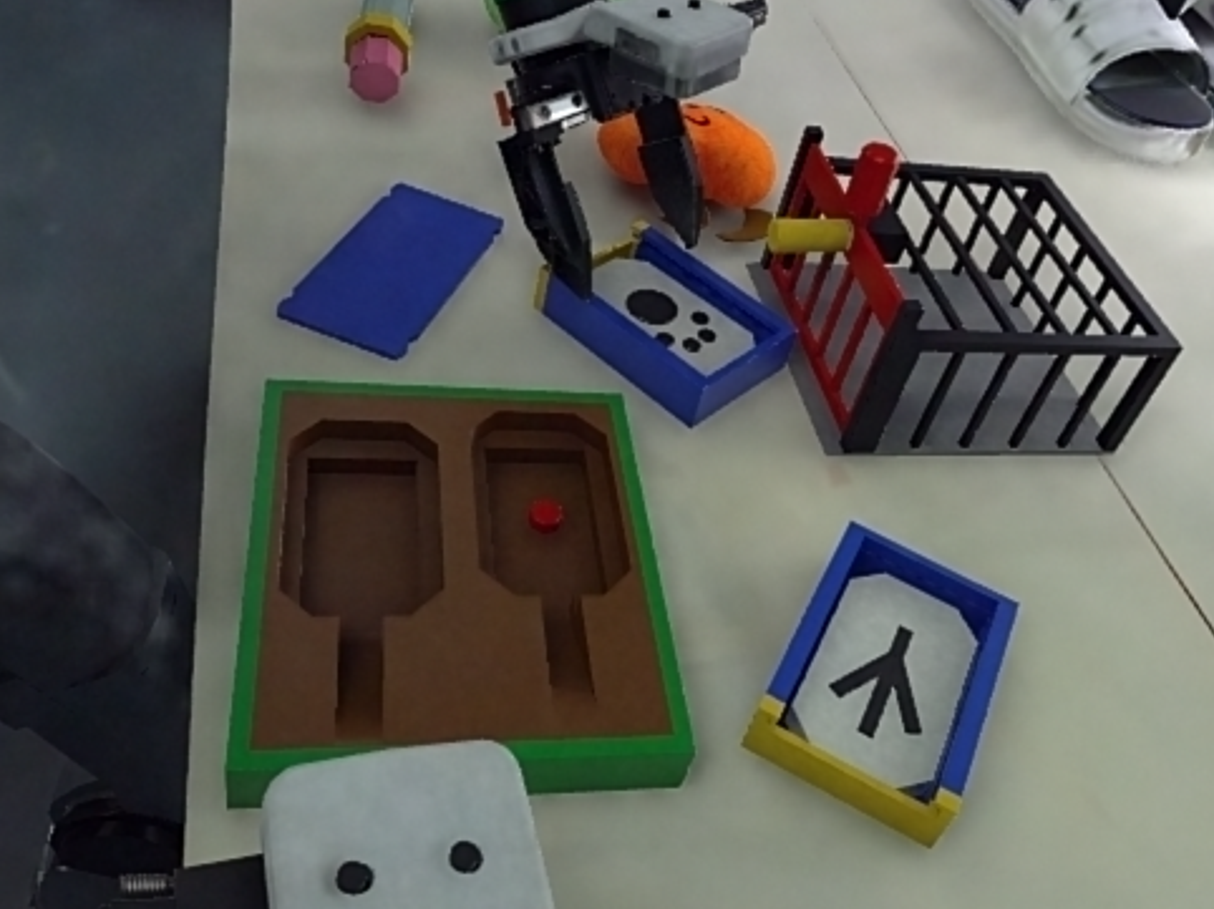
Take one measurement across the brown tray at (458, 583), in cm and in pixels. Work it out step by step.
True size ≈ 13.9 cm
Opposite edges: (244, 594), (659, 574)
Apparent size = √((659 - 244)² + (594 - 574)²) = 415 px
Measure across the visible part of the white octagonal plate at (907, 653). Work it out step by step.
True size ≈ 5.2 cm
Opposite edges: (818, 648), (954, 711)
Apparent size = √((954 - 818)² + (711 - 648)²) = 150 px
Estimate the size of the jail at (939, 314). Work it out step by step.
True size ≈ 20.5 cm
Opposite edges: (751, 276), (1175, 362)
Apparent size = √((1175 - 751)² + (362 - 276)²) = 433 px
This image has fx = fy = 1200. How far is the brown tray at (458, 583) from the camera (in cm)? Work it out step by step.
Distance = focal length · true size / apparent size = 1200 · 13.9 / 415 = 40.2 cm
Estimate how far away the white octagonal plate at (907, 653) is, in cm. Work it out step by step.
Distance = focal length · true size / apparent size = 1200 · 5.2 / 150 = 41.6 cm
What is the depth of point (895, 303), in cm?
48.7
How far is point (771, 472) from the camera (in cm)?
51.1
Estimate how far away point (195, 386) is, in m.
1.579
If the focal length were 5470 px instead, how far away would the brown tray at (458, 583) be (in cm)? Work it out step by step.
Distance = focal length · true size / apparent size = 5470 · 13.9 / 415 = 183.2 cm
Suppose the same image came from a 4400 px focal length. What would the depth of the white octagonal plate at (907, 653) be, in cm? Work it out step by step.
Distance = focal length · true size / apparent size = 4400 · 5.2 / 150 = 152.5 cm
